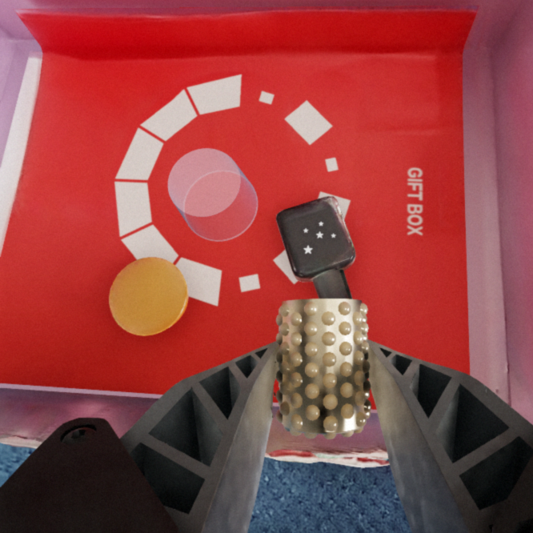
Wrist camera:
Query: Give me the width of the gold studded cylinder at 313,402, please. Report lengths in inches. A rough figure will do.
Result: ~1 in.
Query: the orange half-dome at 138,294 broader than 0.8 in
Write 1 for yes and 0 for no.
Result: 1
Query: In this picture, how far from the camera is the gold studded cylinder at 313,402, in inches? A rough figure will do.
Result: ~4 in.
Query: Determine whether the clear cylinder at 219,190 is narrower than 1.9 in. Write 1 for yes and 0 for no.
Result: 1
